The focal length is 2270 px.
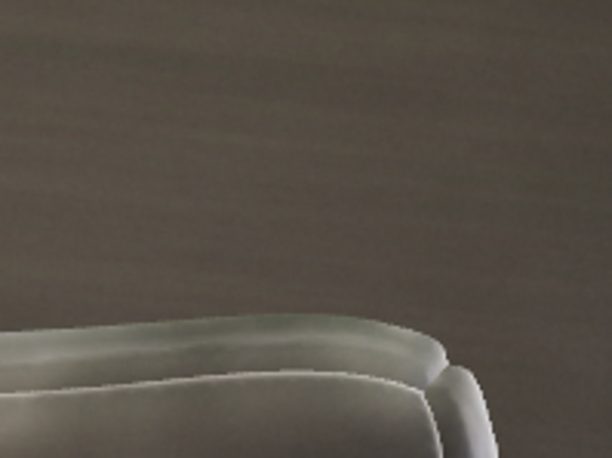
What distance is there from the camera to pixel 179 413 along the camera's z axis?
4.40 inches

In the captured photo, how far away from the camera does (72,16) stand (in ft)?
0.974

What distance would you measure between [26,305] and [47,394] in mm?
179

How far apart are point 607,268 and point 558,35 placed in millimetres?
31

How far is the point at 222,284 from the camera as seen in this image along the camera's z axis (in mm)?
293

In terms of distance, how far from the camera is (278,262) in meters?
0.295

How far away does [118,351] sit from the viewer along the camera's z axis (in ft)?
0.380

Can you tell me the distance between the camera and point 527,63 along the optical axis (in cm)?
30.3

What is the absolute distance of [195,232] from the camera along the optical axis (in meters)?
0.294

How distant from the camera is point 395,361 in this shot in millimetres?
116

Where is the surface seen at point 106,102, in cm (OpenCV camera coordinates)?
(-2.6, -1.6, 29.6)

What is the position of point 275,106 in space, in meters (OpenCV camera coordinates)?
(-0.004, -0.016, 0.298)

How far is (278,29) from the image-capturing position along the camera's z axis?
300 millimetres

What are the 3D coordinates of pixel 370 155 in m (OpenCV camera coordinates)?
(0.008, -0.010, 0.298)
